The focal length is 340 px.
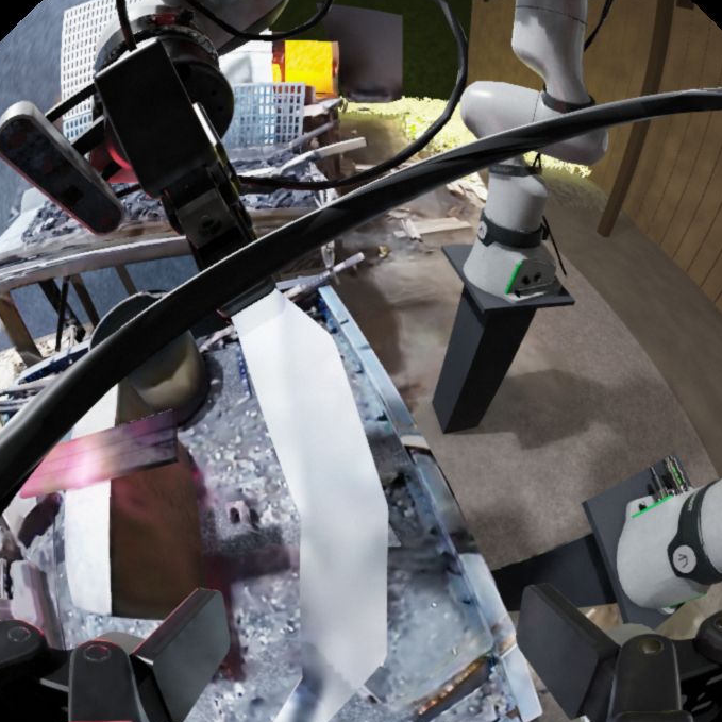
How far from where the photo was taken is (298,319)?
108 mm

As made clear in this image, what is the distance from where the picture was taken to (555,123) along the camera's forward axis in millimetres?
42

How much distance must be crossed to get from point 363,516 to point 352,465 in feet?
0.057

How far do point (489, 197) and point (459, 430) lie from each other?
0.779 metres

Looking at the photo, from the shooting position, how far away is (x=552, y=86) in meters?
0.318

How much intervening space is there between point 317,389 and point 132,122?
110 millimetres

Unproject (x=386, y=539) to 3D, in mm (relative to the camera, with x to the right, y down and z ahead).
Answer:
(8, 58, 99)

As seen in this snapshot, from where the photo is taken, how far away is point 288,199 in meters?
0.767

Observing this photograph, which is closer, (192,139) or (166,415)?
(192,139)

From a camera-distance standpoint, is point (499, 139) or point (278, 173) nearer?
point (499, 139)

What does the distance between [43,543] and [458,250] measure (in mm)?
1128

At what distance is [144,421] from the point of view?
0.323 m

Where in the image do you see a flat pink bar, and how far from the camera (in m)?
[61,474], 0.270 m

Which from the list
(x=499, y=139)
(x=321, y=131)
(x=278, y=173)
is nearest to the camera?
(x=499, y=139)

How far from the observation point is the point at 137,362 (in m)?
0.030

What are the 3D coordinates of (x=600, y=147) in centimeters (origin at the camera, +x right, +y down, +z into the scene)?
(35.7, -32.6, 34.9)

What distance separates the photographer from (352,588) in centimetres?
9.6

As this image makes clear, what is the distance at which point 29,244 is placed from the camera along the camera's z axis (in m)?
0.571
